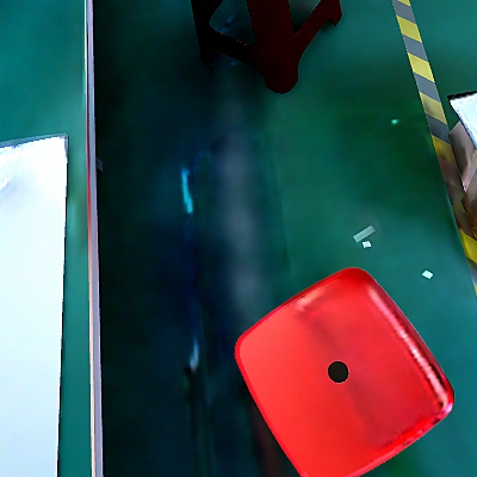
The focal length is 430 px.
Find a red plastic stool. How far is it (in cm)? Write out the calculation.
Pixel: (282, 385)
Opposite edges: (268, 426), (414, 328)
Size in the image = √((414 - 268)² + (426 - 328)²) = 176 px
Actual size ≈ 29.5 cm
Depth = focal length × actual size / size in the image = 430 × 29.5 / 176 = 72.1 cm
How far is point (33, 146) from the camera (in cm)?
57.0
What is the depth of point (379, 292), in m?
0.750
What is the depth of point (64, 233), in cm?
52.4
